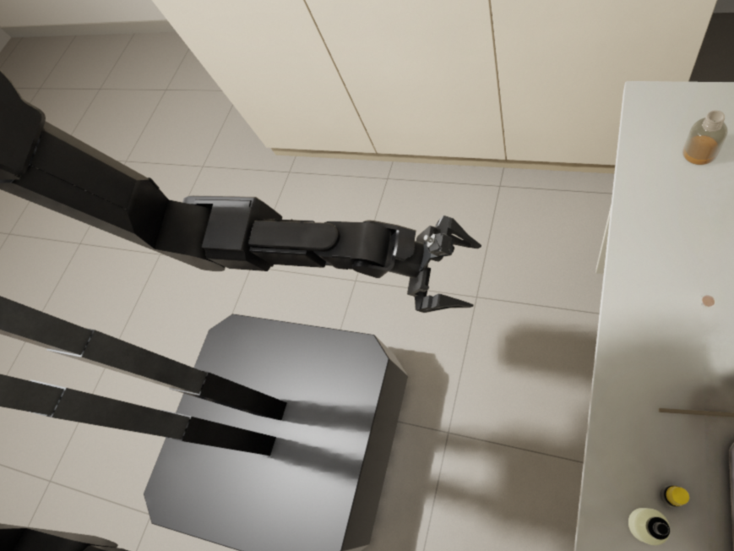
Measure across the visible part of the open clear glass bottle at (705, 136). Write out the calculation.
True size ~ 5.4 cm
Edge pixels: (690, 129), (722, 145)
Apparent size = sqrt((722 - 690)**2 + (145 - 129)**2) = 36 px
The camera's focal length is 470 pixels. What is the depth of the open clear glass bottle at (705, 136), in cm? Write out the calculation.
Depth = focal length * true size / apparent size = 470 * 5.4 / 36 = 70.5 cm
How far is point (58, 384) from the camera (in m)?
1.815
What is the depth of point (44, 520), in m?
1.601
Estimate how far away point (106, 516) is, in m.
1.559
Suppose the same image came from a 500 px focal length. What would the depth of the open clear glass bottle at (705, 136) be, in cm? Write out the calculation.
Depth = focal length * true size / apparent size = 500 * 5.4 / 36 = 75.0 cm
